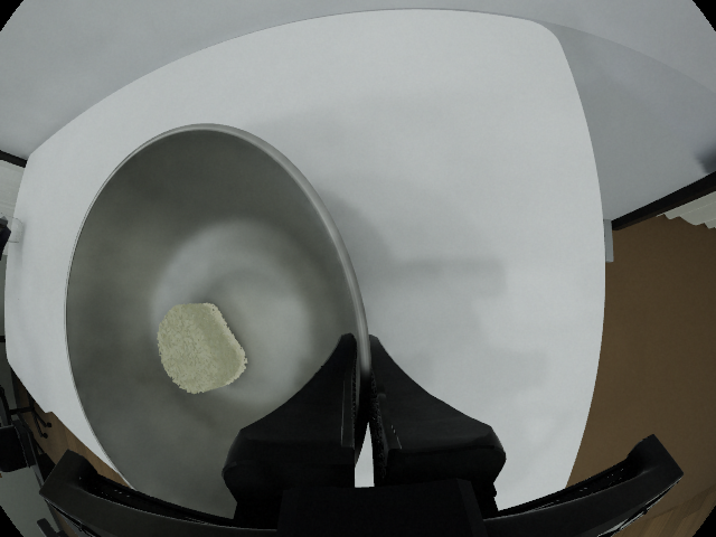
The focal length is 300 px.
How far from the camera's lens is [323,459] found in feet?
0.131

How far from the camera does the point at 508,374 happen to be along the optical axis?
173mm

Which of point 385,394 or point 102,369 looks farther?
point 102,369

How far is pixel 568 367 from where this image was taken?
163 mm

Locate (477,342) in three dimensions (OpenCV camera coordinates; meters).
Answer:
(0.078, 0.049, 0.179)

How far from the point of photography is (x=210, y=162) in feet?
0.473

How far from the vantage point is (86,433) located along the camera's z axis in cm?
25.5

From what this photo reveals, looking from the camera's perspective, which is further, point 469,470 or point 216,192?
point 216,192

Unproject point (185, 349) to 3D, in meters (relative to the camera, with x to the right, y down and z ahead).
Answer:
(-0.115, 0.054, 0.169)

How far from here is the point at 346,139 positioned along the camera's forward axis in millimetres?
211

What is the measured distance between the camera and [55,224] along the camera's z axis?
0.308 metres

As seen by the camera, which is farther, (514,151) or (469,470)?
(514,151)

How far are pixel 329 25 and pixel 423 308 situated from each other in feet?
0.941

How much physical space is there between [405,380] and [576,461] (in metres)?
1.244

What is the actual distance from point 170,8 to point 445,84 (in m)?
0.321

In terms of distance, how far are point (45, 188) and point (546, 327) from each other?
808 mm

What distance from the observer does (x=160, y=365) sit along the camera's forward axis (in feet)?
0.633
